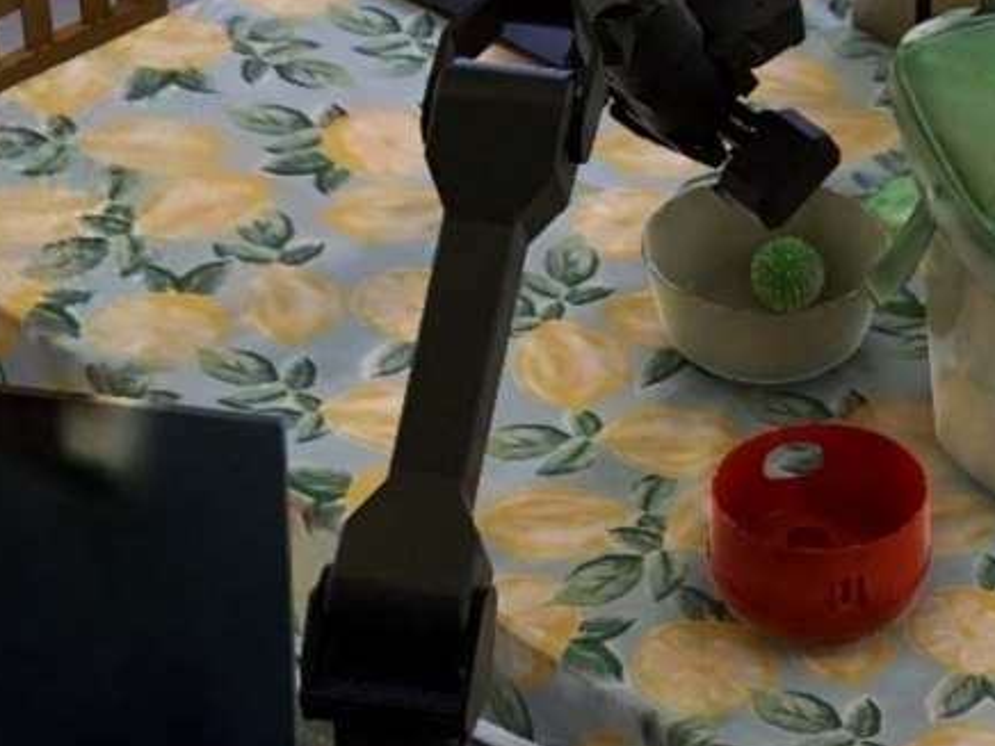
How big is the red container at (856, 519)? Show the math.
Physical size ~ 11.9 cm
Edges: (709, 533), (928, 533)
Size in pixels = 928 - 709 = 219 px
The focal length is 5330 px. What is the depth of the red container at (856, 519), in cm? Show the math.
Depth = focal length * physical size / size in pixels = 5330 * 11.9 / 219 = 289.6 cm
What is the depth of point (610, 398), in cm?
310.2
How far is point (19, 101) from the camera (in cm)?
335.0
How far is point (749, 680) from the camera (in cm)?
289.0
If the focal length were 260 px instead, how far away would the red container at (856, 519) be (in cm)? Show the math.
Depth = focal length * physical size / size in pixels = 260 * 11.9 / 219 = 14.1 cm
